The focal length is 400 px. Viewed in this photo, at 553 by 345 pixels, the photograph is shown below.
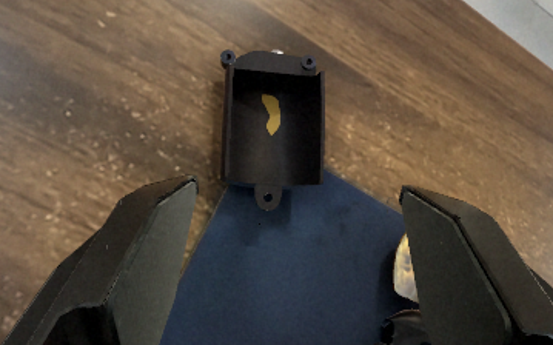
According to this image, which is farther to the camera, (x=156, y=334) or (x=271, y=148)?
(x=271, y=148)

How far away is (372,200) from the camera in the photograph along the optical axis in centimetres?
17.1

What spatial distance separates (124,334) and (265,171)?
95 millimetres

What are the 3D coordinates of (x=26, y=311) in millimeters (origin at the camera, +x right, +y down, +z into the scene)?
(-39, 22, 63)

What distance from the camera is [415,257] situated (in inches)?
3.74

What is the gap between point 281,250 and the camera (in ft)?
0.509

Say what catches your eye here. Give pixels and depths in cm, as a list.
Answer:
- black motor cover [258,144]: 15.5 cm

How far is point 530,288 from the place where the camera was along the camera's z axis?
62 mm

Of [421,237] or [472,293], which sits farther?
[421,237]

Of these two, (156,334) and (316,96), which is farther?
(316,96)

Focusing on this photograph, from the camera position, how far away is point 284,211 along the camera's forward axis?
0.157 metres

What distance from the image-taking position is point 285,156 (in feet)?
0.508

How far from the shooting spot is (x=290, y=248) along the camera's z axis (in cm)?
15.6

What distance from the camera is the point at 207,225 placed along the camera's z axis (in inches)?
5.79

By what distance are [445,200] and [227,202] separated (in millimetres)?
83

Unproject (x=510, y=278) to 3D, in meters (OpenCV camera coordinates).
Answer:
(0.036, 0.016, 0.063)

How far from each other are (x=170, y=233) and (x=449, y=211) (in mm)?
57
